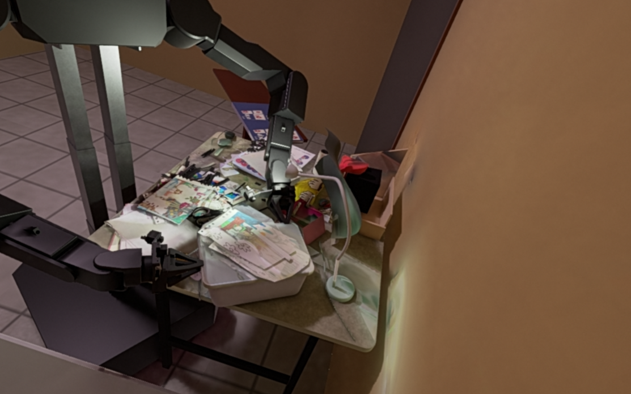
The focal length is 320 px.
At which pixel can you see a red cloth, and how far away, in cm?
(352, 166), 112.7 cm

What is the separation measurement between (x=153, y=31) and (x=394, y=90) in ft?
5.53

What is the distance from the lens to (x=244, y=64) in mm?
948

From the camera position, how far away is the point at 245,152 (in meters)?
1.29

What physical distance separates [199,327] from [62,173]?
1.46 m

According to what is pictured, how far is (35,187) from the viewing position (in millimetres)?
1982

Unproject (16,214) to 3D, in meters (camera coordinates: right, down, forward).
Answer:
(-0.572, 0.034, 0.644)

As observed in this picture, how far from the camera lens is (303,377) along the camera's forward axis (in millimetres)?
1467

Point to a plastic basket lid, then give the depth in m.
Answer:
[220,275], 0.724 m

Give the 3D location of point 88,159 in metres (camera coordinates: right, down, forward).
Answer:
(-0.658, -0.107, 0.972)

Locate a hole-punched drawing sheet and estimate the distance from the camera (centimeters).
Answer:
[262, 257], 78.0 centimeters

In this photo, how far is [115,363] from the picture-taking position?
1.18m

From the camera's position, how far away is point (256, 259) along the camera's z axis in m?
0.77

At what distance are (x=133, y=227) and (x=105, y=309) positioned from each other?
607 mm

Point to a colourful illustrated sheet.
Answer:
(191,195)

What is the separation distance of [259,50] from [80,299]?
45.99 inches

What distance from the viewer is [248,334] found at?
5.146 ft

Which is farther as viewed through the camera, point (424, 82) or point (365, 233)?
point (424, 82)

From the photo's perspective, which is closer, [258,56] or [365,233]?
[258,56]

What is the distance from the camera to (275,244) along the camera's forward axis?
82.3 centimetres

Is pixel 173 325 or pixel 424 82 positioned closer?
pixel 173 325
